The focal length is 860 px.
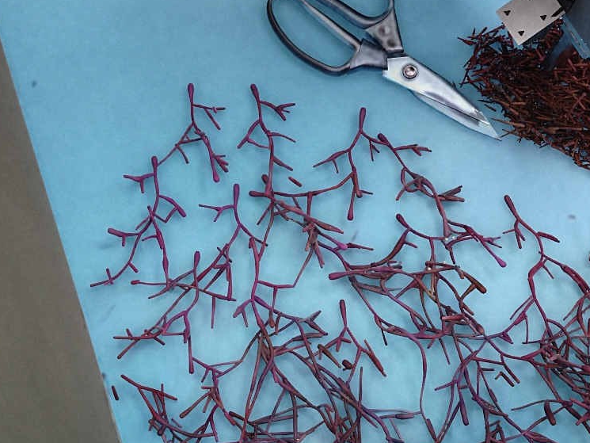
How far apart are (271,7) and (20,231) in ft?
0.883

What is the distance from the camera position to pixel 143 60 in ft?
2.226

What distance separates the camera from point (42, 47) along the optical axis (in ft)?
2.244

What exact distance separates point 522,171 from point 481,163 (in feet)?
0.101

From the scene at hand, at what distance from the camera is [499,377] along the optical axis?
24.16 inches

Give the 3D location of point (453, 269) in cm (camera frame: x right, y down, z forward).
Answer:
(11.7, 3.6, 63.2)

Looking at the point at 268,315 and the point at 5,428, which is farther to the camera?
the point at 268,315

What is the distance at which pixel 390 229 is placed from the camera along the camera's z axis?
641 mm

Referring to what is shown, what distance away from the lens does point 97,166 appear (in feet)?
2.165

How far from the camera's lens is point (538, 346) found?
2.026 ft

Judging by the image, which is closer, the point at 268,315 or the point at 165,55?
the point at 268,315

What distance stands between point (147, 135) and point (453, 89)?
239 mm

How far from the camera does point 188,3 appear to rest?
0.688 meters

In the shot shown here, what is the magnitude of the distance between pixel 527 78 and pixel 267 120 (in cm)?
20.1

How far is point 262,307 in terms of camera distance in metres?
0.631

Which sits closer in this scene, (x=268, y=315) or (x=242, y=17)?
(x=268, y=315)

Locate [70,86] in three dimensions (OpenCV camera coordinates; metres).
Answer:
(-0.177, -0.106, 0.676)
